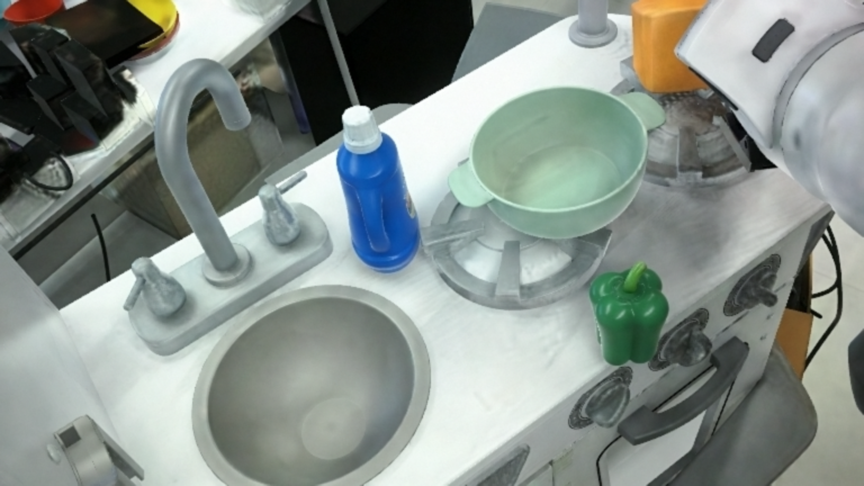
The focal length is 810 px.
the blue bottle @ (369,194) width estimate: 0.047 m
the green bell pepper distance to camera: 0.485 m
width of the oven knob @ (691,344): 0.033 m
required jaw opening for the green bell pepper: 0.044 m
